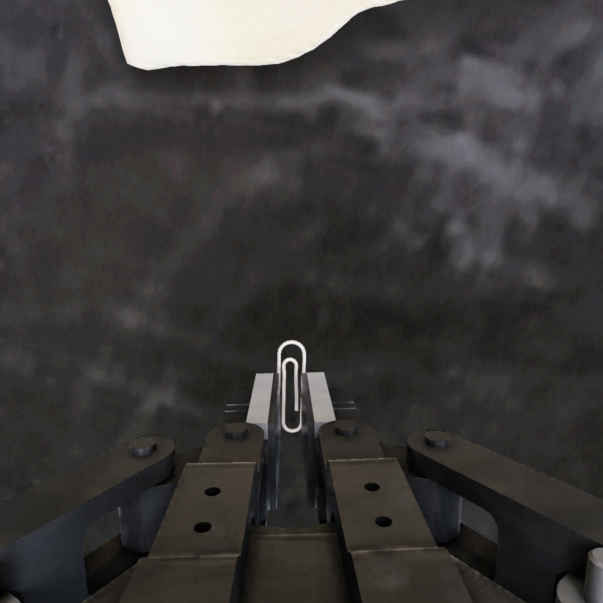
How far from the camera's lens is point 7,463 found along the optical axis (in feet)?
0.64

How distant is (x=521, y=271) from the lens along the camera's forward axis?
0.595 ft

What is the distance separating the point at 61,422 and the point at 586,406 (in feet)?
0.62

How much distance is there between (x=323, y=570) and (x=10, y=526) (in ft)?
0.16

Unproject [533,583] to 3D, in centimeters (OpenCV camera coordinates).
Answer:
(3.8, 4.7, 8.8)

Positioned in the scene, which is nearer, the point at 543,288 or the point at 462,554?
the point at 462,554

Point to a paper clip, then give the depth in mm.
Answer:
(296, 406), 159 mm

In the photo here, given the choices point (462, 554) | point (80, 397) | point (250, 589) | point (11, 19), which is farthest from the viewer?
point (80, 397)

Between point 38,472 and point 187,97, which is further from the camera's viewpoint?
point 38,472

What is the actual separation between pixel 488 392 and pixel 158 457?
0.422 feet

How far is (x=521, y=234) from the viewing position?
0.586 feet

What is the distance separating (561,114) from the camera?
0.17 metres

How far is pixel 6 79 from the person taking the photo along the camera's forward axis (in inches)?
6.51

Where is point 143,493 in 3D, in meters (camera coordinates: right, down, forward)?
(-0.030, 0.037, 0.103)

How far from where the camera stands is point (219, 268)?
17.9cm

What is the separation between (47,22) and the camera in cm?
16.2

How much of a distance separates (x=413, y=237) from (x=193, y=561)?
135 millimetres

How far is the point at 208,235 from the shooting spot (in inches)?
6.96
